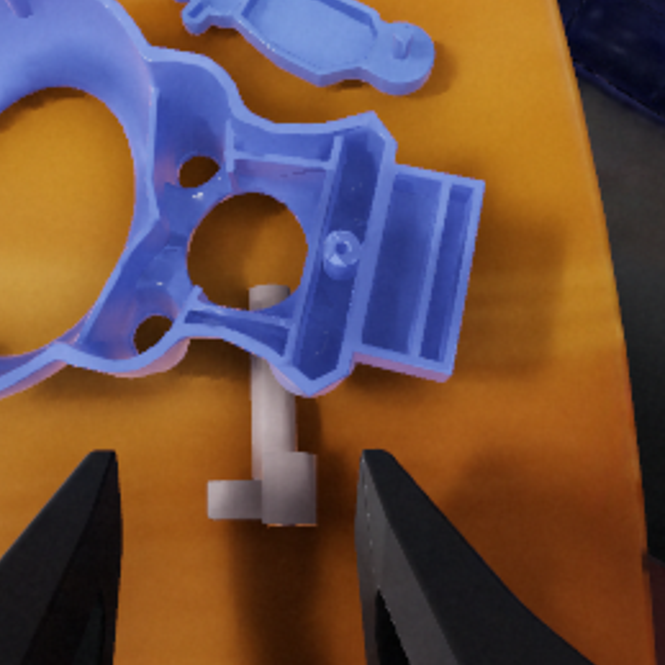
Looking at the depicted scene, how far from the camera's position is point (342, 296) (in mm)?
126

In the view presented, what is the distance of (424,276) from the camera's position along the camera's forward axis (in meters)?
0.112

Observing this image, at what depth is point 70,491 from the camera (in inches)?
3.63

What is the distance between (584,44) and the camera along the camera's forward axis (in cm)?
89.1

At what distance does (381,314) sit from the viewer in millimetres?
117

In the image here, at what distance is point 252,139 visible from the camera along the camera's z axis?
118mm

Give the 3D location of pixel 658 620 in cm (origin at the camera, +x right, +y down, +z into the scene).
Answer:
(17.9, 15.5, 56.2)

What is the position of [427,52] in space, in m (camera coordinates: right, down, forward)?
(0.014, -0.043, 0.137)

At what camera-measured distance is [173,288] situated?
0.409 feet

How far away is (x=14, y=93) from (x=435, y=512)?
3.64 inches

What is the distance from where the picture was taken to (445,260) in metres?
0.118
